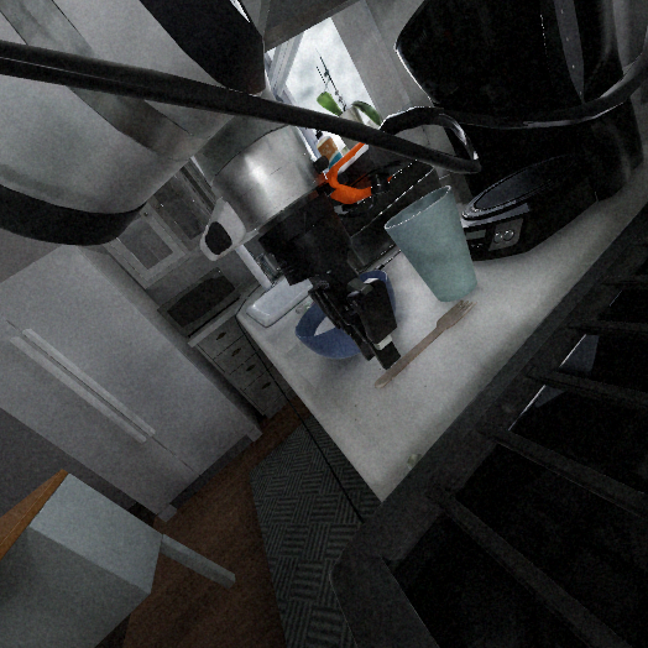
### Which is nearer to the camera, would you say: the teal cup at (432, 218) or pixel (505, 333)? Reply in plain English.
Between pixel (505, 333) and the teal cup at (432, 218), the nearer to the camera turns out to be pixel (505, 333).

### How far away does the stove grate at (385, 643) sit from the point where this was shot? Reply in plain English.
Looking through the camera, the stove grate at (385, 643) is about 4.8 inches away.

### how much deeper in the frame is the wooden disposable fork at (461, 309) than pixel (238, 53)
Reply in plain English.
Taking pixel (238, 53) as the reference, the wooden disposable fork at (461, 309) is farther away by 8.2 inches.

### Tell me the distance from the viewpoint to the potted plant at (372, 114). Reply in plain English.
The image puts the potted plant at (372, 114) at a depth of 32.6 inches.

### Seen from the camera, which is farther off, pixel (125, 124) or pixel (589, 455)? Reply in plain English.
When pixel (125, 124) and pixel (589, 455) are compared by camera distance, the farther is pixel (589, 455).

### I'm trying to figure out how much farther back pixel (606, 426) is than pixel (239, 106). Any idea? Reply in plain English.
Along the optical axis, pixel (606, 426) is offset behind pixel (239, 106) by 4.5 inches.

